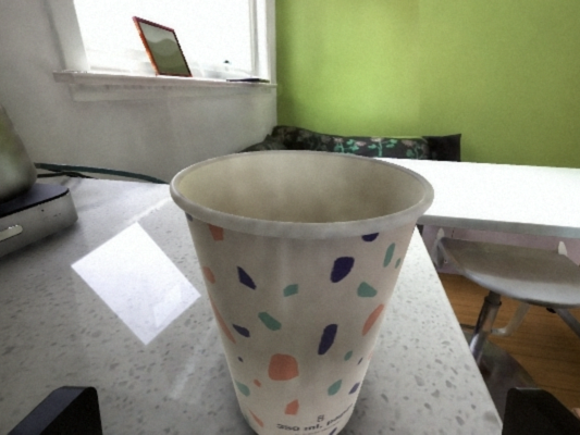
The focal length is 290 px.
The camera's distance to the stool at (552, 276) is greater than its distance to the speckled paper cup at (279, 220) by 71 centimetres.
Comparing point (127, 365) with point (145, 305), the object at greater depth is point (145, 305).
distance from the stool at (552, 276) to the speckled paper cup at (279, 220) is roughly 108 centimetres
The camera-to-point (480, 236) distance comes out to 164 centimetres.
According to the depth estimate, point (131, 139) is 78 centimetres from the camera.
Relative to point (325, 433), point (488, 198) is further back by 81 centimetres.
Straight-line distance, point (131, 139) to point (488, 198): 108 centimetres.
